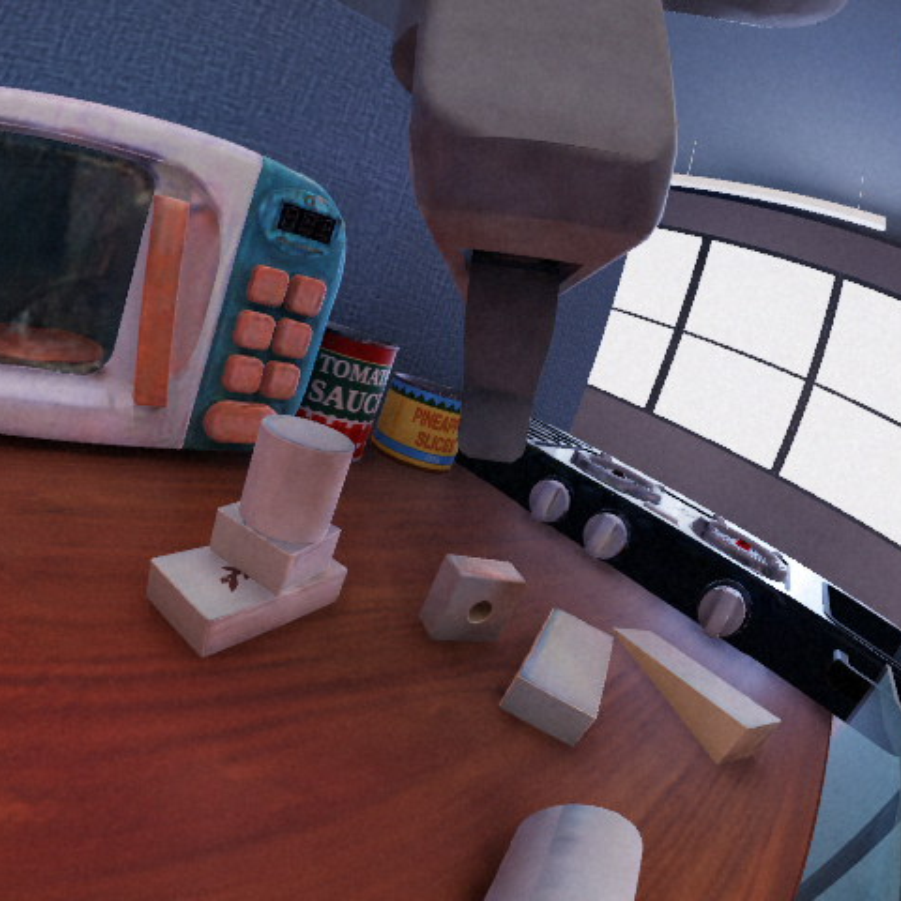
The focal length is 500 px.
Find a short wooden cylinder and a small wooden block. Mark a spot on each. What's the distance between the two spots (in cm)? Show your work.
Short wooden cylinder: pixel (301, 462), depth ≈ 13.5 cm
Small wooden block: pixel (460, 599), depth ≈ 16.7 cm
Offset in the image plane ≈ 6.9 cm
Depth offset = 16.7 - 13.5 = 3.2 cm
Distance = sqrt(offset in the image plane^2 + depth offset^2) = sqrt(6.9^2 + 3.2^2) = 7.6 cm
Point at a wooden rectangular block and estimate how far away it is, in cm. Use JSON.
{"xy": [554, 704], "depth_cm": 13.5}
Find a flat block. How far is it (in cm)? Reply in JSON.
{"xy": [213, 588], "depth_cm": 13.5}
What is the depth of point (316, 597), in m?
0.162
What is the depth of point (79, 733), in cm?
8.6
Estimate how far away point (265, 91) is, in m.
0.266
